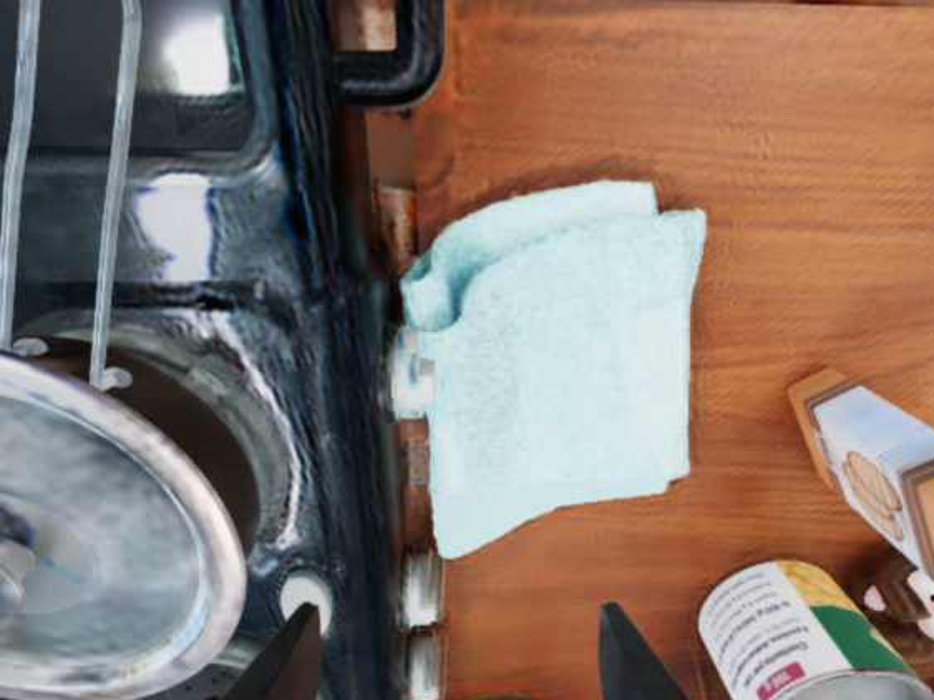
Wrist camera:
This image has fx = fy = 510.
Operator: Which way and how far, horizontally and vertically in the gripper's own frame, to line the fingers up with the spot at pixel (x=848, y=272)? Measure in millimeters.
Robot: In gripper coordinates, pointing the fingers straight at the spot at pixel (x=848, y=272) calls for a shift of 129 mm to the right and 64 mm up.
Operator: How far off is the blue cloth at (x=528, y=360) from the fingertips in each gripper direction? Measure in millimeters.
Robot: Move the gripper 21 mm to the right, 35 mm up and 97 mm forward.
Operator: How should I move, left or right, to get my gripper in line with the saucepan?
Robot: Left, that's it.
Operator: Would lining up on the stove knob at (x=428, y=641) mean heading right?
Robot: nope
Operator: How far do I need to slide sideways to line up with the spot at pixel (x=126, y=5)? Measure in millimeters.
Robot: Roughly 48 mm to the left for the spot at pixel (x=126, y=5).
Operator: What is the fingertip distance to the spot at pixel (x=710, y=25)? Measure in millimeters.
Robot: Roughly 168 mm.
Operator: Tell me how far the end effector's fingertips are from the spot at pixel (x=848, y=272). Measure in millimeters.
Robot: Distance is 175 mm.
